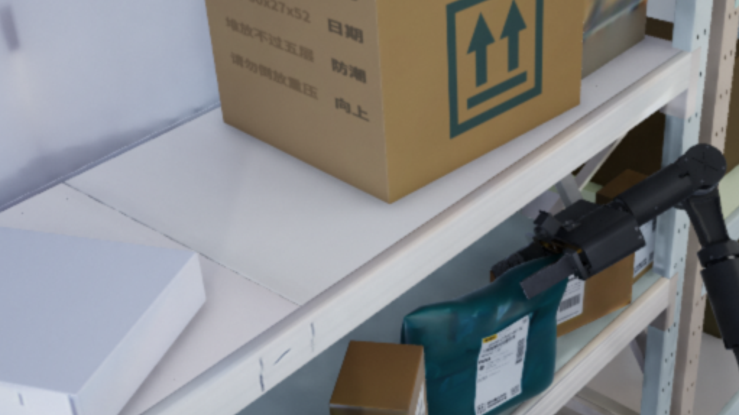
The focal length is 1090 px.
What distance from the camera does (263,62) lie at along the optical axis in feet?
3.89

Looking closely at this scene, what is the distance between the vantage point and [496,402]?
4.370ft

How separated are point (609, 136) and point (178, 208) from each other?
0.52m

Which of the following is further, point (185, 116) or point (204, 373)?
point (185, 116)

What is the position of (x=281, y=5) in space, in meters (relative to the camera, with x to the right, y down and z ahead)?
(-0.090, -0.207, 1.118)

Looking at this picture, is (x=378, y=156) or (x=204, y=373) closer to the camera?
(x=204, y=373)

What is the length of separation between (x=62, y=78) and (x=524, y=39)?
19.91 inches

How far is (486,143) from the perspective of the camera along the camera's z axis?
1.19m

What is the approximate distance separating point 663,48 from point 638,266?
0.34 m

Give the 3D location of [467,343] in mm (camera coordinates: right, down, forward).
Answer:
(113, 157, 1248)

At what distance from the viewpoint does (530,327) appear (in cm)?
129.5

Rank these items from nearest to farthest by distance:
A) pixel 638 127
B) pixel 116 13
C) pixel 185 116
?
pixel 116 13
pixel 185 116
pixel 638 127

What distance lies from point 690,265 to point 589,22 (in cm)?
52.1

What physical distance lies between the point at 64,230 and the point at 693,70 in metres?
0.82

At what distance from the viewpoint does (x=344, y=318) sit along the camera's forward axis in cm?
101.1

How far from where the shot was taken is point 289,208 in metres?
1.12

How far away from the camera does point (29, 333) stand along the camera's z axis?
2.875ft

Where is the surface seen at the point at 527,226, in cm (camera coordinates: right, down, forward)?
(25.2, 3.0, 172.7)

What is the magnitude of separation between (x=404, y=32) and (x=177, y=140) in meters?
0.36

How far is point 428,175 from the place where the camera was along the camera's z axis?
1.14 meters

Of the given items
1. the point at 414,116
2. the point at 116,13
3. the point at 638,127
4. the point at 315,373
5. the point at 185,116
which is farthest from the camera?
the point at 638,127

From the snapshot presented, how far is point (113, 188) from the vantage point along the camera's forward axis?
1187 mm

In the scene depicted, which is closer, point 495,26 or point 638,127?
point 495,26
